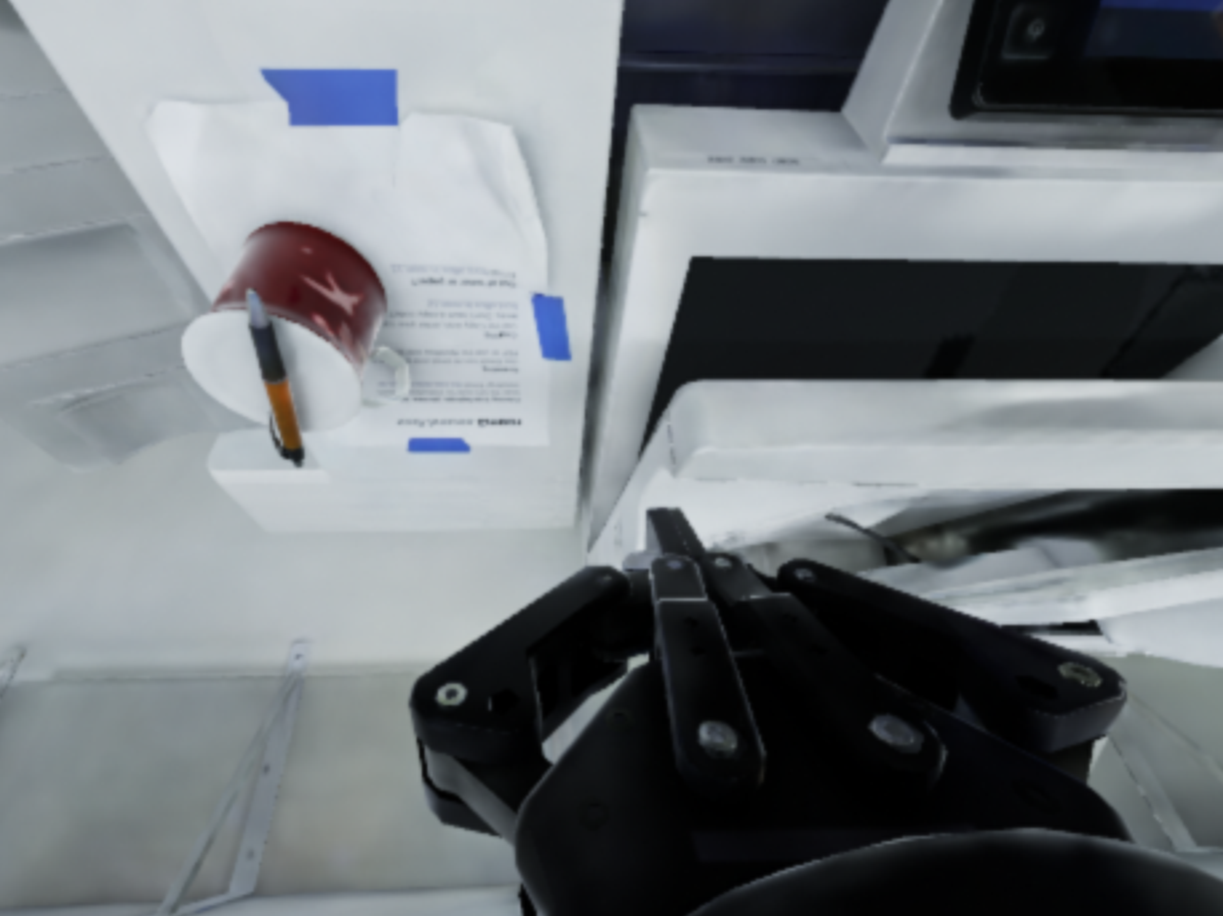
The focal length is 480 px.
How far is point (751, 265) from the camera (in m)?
0.314
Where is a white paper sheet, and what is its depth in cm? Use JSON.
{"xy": [343, 140], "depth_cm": 26.1}
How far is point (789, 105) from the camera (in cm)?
37.4
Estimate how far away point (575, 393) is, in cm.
42.7
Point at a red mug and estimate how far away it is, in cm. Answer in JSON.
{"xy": [305, 268], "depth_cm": 27.6}
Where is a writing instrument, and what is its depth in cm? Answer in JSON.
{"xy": [265, 340], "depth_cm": 24.1}
